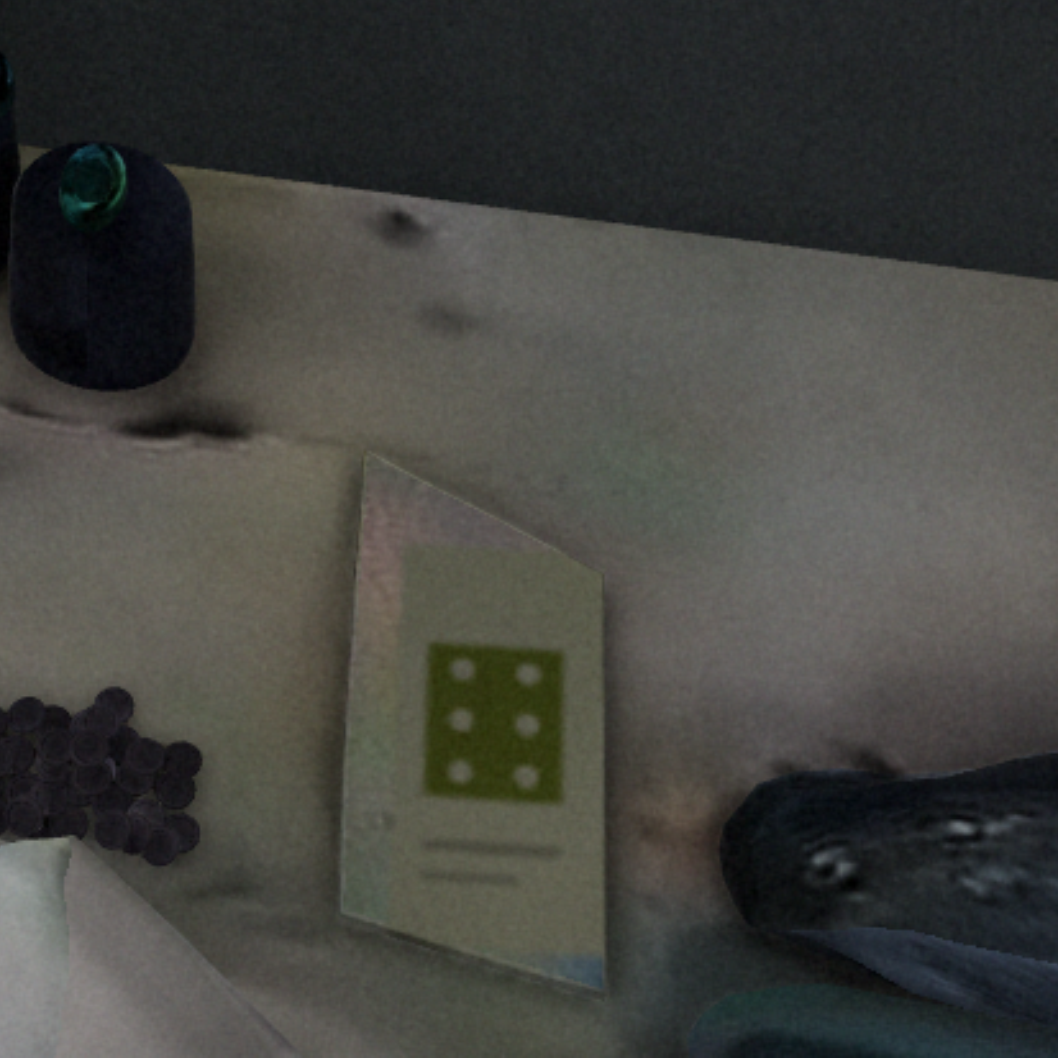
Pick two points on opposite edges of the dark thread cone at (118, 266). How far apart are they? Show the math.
Real span ≈ 6.9 cm
Opposite edges: (8, 266), (194, 266)
Span in pixels = 194 - 8 = 186 px
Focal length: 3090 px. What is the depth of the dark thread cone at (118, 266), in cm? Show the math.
Distance from the camera = focal length · real span / span in pixels = 3090 · 6.9 / 186 = 114.6 cm
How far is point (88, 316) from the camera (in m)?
1.132
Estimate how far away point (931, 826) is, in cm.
107.6
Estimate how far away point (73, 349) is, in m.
1.155
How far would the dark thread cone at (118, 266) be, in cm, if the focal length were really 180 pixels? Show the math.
Distance from the camera = focal length · real span / span in pixels = 180 · 6.9 / 186 = 6.7 cm
